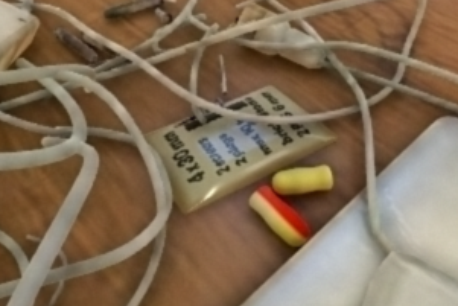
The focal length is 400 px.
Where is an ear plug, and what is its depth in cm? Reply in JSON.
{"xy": [285, 218], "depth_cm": 16.0}
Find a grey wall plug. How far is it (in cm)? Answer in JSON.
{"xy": [136, 6], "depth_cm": 25.8}
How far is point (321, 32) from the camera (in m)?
0.243
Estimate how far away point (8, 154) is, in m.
0.120
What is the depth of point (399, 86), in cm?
20.2
